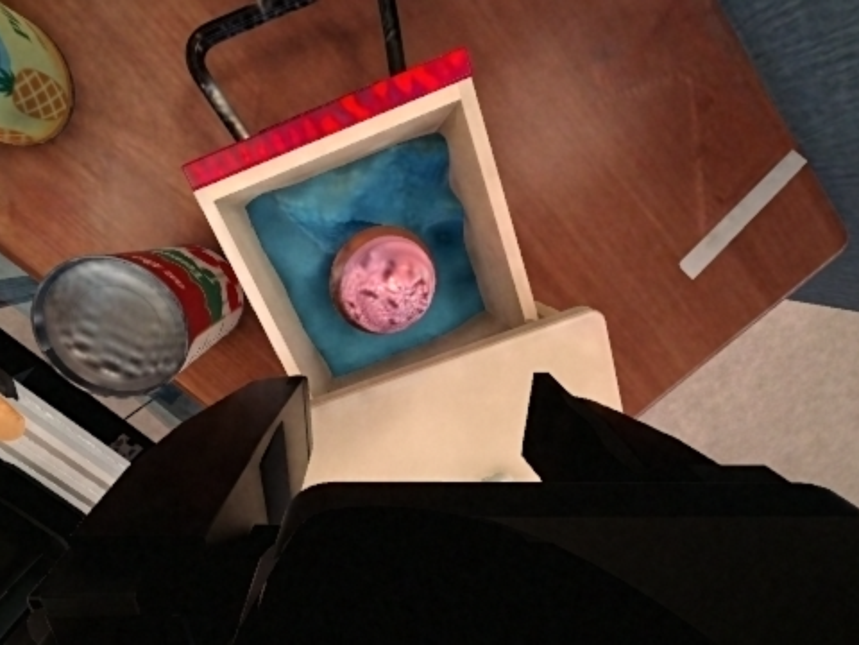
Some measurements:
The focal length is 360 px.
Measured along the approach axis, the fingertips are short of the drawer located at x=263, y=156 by 7.1 cm.
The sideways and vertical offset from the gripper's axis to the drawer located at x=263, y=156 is 5.2 cm left and 6.2 cm up.
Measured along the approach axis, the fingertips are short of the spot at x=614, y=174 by 16.6 cm.
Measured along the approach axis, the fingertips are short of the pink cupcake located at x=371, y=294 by 6.6 cm.
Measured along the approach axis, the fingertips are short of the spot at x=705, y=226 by 16.7 cm.
